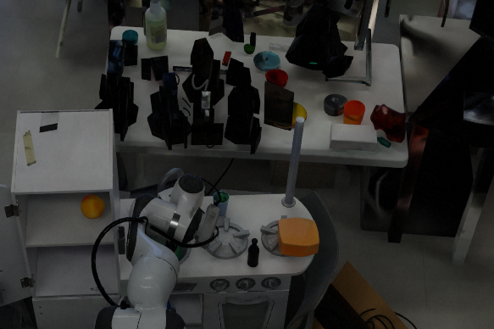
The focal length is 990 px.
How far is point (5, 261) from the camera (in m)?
2.69
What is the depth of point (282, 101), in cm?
355.7
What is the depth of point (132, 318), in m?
2.27
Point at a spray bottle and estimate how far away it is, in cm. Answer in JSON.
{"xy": [157, 21], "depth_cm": 367.5}
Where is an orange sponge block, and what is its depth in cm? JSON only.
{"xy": [293, 241], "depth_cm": 283.1}
